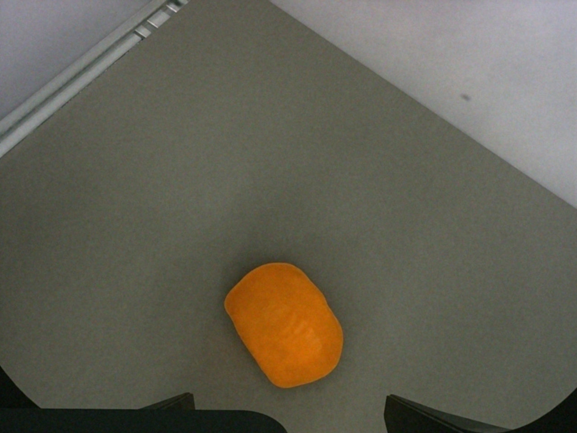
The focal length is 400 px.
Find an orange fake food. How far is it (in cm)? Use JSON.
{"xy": [281, 340], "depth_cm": 25.2}
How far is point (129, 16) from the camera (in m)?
0.46
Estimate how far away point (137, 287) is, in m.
0.31
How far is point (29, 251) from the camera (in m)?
0.30
